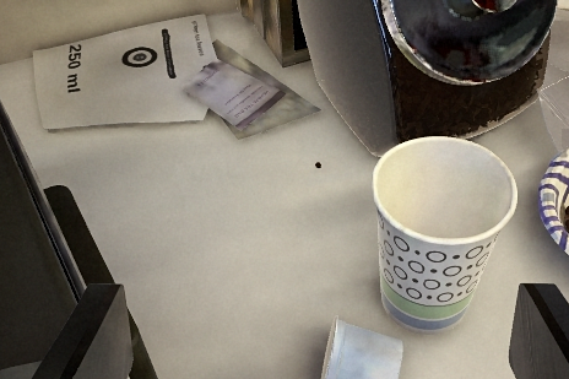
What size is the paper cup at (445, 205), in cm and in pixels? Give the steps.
True size ≈ 12.8 cm
Opposite edges: (439, 136), (456, 324)
Size in pixels = √((456 − 439)² + (324 − 136)²) = 189 px
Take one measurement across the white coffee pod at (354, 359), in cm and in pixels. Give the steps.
True size ≈ 4.6 cm
Opposite edges: (325, 354), (399, 367)
Size in pixels = √((399 − 325)² + (367 − 354)²) = 75 px
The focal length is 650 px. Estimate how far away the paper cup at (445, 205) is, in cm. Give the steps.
Distance from the camera = focal length × true size ÷ size in pixels = 650 × 12.8 ÷ 189 = 44.0 cm
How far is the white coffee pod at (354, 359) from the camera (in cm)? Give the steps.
Distance from the camera = focal length × true size ÷ size in pixels = 650 × 4.6 ÷ 75 = 39.9 cm
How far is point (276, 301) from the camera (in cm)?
47.1
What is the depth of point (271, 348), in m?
0.446
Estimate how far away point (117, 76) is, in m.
0.634
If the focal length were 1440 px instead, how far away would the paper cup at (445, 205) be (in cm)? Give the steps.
Distance from the camera = focal length × true size ÷ size in pixels = 1440 × 12.8 ÷ 189 = 97.5 cm
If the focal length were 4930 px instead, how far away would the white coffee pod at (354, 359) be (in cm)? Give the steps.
Distance from the camera = focal length × true size ÷ size in pixels = 4930 × 4.6 ÷ 75 = 302.4 cm
